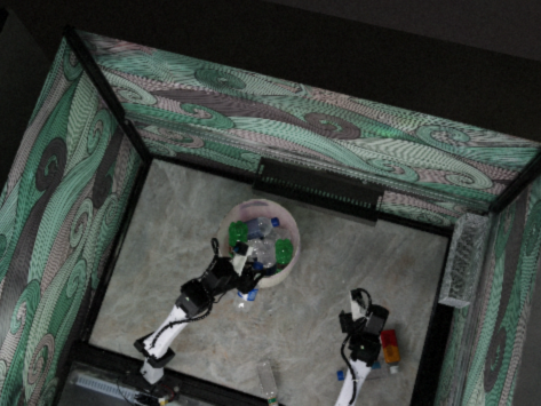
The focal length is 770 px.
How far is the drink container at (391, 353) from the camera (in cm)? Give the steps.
Physical span ≈ 12.6 cm
Edge pixels: (386, 329), (394, 368)
Apparent span = √((394 - 386)² + (368 - 329)²) = 40 px
Depth = focal length · physical span / apparent span = 770 · 12.6 / 40 = 242.6 cm
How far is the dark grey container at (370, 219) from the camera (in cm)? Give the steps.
Physical span ≈ 12.2 cm
Edge pixels: (312, 210), (322, 172)
Apparent span = √((322 - 312)² + (210 - 172)²) = 39 px
Depth = focal length · physical span / apparent span = 770 · 12.2 / 39 = 240.9 cm
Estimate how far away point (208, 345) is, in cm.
262.2
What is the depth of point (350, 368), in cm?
211.1
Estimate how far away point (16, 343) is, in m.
2.19
